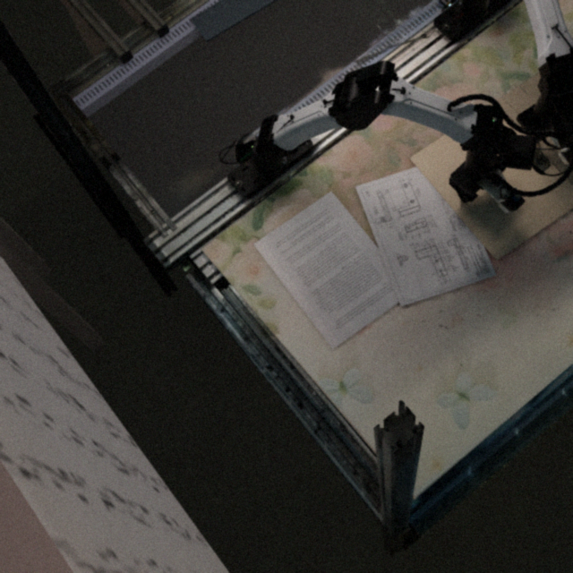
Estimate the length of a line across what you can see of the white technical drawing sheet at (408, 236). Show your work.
Real size ≈ 18.7 cm
Edges: (379, 248), (460, 217)
Size in the image = √((460 − 379)² + (248 − 217)²) = 87 px
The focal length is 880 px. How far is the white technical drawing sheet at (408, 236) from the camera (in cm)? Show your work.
Depth = focal length × real size ÷ size in the image = 880 × 18.7 ÷ 87 = 189.1 cm
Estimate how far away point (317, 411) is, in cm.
182.8
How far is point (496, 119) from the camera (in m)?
1.66
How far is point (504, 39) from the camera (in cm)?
204.4
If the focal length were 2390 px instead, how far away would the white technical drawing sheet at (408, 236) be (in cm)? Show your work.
Depth = focal length × real size ÷ size in the image = 2390 × 18.7 ÷ 87 = 513.7 cm
